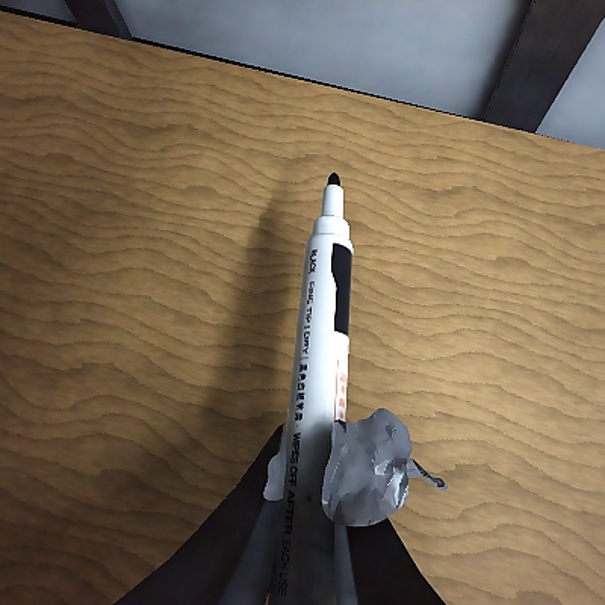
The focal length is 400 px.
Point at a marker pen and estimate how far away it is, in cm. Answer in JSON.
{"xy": [298, 511], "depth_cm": 8.9}
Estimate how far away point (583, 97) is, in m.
0.213
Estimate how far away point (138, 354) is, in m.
0.137
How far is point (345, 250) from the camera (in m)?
0.117
